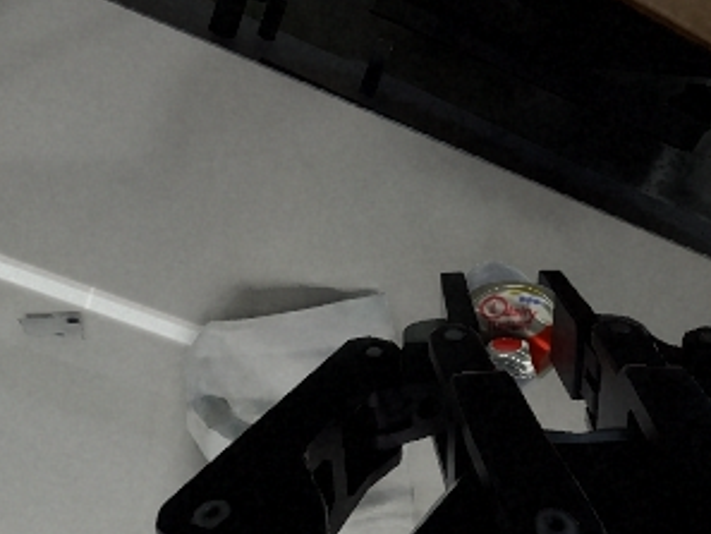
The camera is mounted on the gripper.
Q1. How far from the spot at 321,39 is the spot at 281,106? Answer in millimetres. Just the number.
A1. 865

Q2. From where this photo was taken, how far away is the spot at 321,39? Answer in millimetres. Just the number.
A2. 979

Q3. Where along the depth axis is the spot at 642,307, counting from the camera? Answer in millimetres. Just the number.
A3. 217

